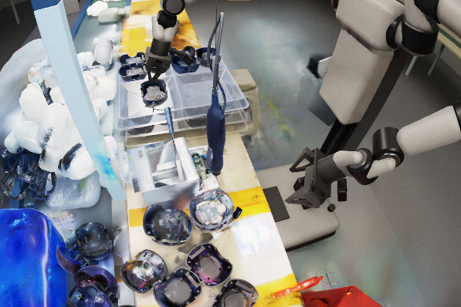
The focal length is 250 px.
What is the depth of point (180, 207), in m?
0.613
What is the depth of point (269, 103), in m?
2.071
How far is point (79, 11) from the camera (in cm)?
165.7
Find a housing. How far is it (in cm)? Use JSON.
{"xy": [145, 86], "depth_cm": 78.3}
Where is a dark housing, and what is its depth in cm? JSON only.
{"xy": [145, 272], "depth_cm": 50.4}
